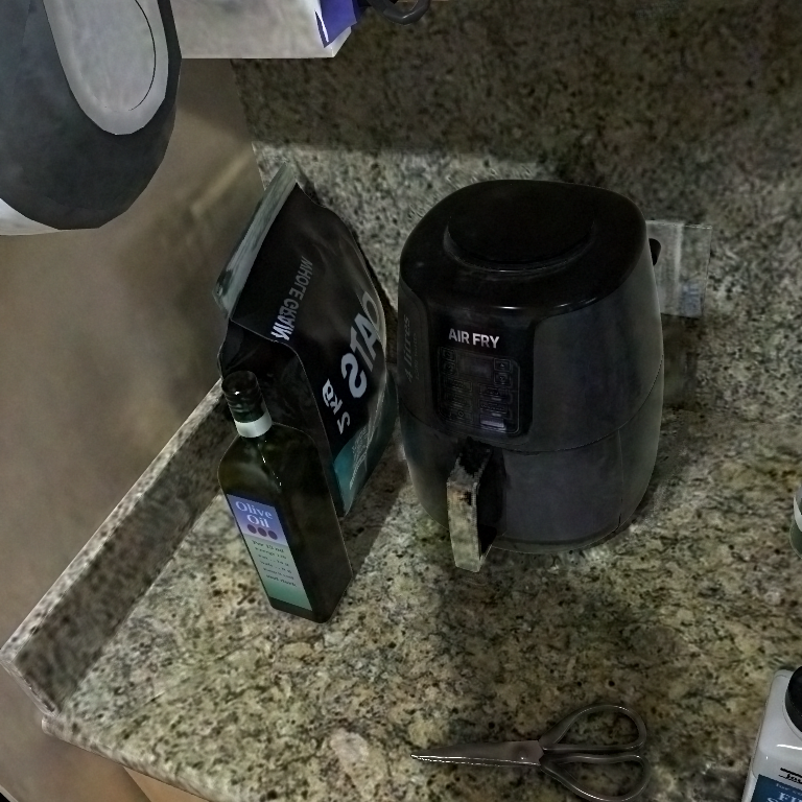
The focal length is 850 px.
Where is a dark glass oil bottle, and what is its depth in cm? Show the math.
Position in the image: (279, 490)
Endpoints: (241, 535), (333, 502)
Span in the image = sqrt((333 - 241)^2 + (535 - 502)^2) = 98 px
Real span: about 9.5 cm
Depth = focal length * real span / span in the image = 850 * 9.5 / 98 = 82.4 cm
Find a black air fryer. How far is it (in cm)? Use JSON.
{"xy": [529, 268], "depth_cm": 75.1}
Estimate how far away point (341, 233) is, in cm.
104.5
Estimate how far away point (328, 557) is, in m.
0.868
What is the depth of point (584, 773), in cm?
74.9
